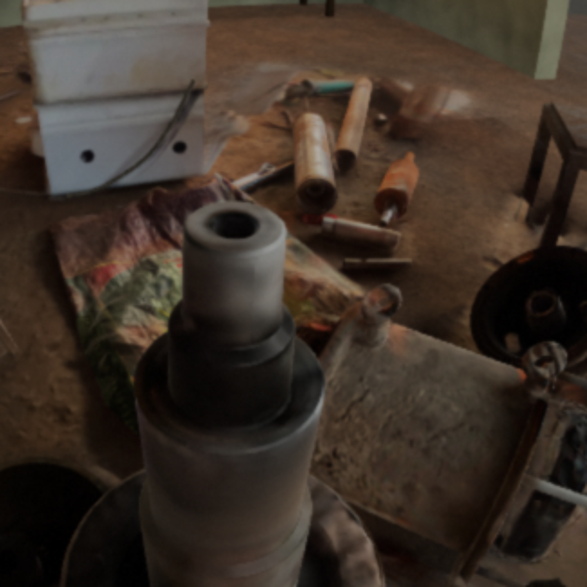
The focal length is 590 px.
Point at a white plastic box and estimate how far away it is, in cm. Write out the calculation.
Pixel: (111, 134)
Edges: (32, 90), (205, 73)
Size in pixels = √((205 - 32)² + (90 - 73)²) = 174 px
Real size ≈ 41.1 cm
Depth = focal length × real size / size in pixels = 590 × 41.1 / 174 = 139.4 cm
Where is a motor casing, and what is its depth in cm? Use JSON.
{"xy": [436, 419], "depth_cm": 52.0}
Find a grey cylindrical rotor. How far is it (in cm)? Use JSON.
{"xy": [172, 568], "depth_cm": 12.4}
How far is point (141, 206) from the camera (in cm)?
133.3
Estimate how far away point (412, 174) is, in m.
1.404
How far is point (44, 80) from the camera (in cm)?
128.0
